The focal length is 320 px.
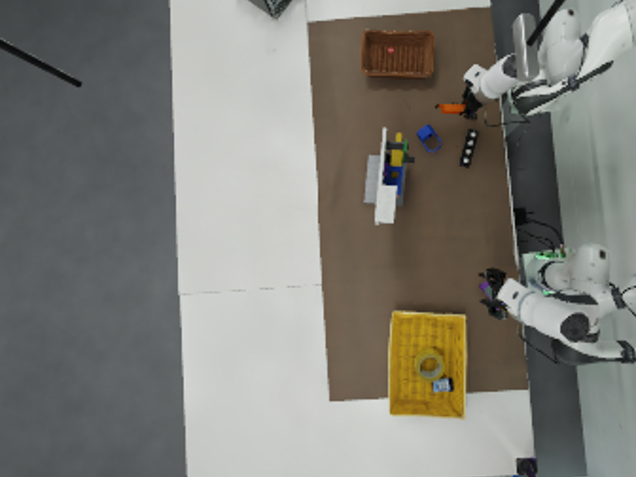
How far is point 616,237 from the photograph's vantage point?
4.289 feet

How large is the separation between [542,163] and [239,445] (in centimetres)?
220.7

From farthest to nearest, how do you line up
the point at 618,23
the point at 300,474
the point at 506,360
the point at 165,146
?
the point at 165,146 → the point at 300,474 → the point at 506,360 → the point at 618,23

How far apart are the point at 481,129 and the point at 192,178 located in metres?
1.237

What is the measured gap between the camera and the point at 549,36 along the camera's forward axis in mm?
944

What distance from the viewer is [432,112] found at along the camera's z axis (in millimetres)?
1259

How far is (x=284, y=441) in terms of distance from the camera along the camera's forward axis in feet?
4.580

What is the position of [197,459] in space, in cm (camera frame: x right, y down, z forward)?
(-45.2, 88.6, 148.3)

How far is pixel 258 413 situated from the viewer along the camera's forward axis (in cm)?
142.1

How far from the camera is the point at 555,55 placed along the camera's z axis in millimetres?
924

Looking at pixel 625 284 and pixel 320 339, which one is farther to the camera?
pixel 320 339

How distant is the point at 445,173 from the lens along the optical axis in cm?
124.5

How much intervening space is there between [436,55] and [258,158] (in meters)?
0.871

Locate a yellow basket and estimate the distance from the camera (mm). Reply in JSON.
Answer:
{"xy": [406, 387], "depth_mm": 1267}

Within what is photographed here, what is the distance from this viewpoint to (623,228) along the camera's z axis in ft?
4.109

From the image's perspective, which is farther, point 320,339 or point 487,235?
point 320,339

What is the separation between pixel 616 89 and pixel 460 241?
3.478ft

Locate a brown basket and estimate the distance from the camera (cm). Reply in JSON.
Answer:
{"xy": [413, 65], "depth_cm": 126.7}

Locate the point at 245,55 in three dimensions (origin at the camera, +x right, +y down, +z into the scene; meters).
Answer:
(-0.289, -0.796, 1.445)
